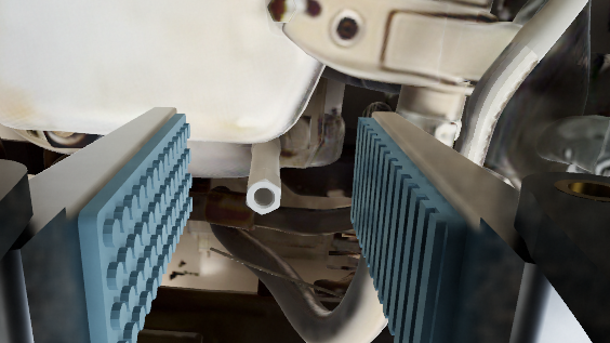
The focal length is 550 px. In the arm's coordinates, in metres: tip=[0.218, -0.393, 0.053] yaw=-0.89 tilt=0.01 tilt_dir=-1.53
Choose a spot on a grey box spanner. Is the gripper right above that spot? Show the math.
Grey box spanner: pixel (270, 184)
Going straight down, the gripper lands at: (273, 103)
Error right in the image ≈ 0.000 m
Error up in the image ≈ -0.024 m
Image right, in the arm's axes = (cos(yaw), sin(yaw)) = (cos(-0.89), sin(-0.89)) = (0.629, -0.777)
Image up, in the arm's axes = (-sin(yaw), cos(yaw)) = (0.777, 0.629)
Move = error right × image right + error up × image up = 0.000 × (0.629, -0.777) + (-0.024) × (0.777, 0.629) = (-0.019, -0.015) m
Goal = tip + move = (0.218, -0.393) + (-0.019, -0.015) = (0.199, -0.408) m
Distance to move = √((-0.019)² + (-0.015)²) = 0.024 m
Lined up (within 0.02 m)? 0.024 ≥ 0.02, so no
